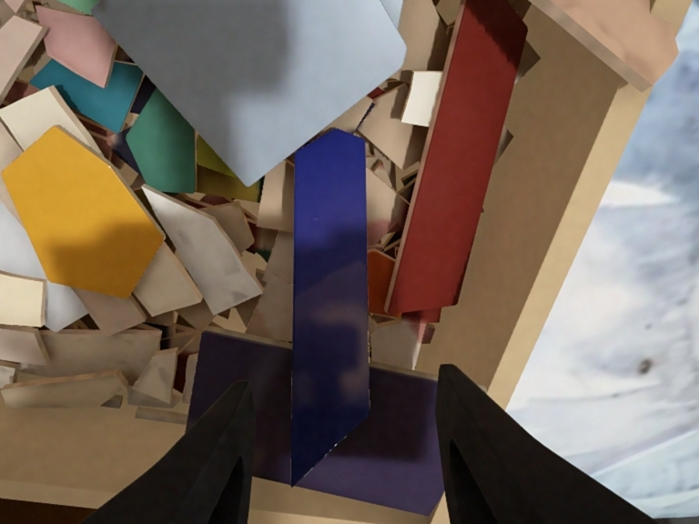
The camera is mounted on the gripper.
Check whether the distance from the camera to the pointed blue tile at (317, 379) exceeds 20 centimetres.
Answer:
Nope
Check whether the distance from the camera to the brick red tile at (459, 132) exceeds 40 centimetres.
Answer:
Nope
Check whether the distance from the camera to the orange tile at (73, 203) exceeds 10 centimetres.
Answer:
Yep
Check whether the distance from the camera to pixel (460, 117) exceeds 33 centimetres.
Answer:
Nope
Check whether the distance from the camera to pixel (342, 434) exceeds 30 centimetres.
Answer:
Nope
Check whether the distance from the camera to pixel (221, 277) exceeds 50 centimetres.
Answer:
Nope
